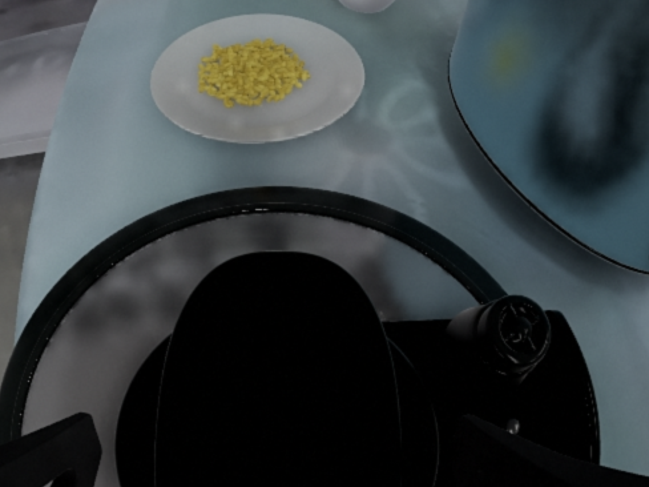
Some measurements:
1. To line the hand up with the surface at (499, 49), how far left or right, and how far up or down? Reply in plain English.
Adjust 114 mm to the right and 113 mm up.
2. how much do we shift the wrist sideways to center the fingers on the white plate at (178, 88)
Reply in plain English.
70 mm to the left to line up with the white plate at (178, 88).
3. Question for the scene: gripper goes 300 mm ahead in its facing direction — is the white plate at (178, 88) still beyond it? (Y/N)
N
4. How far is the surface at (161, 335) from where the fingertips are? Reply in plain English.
Distance is 71 mm.
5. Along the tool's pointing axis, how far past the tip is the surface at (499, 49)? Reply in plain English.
121 mm forward.
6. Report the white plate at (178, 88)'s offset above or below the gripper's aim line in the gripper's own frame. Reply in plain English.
Moving 96 mm up aligns it.
